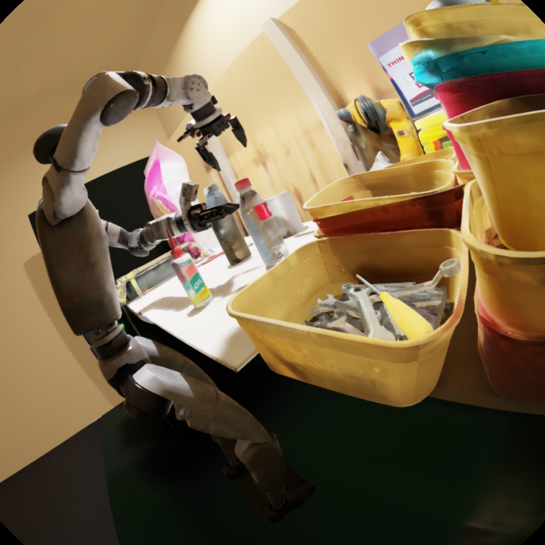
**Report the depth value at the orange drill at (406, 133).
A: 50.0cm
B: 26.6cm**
A

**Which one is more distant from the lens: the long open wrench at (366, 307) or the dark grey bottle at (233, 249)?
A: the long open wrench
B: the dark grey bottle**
B

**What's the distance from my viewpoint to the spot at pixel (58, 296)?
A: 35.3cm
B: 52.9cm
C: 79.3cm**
A

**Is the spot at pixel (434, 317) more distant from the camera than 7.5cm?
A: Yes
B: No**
A

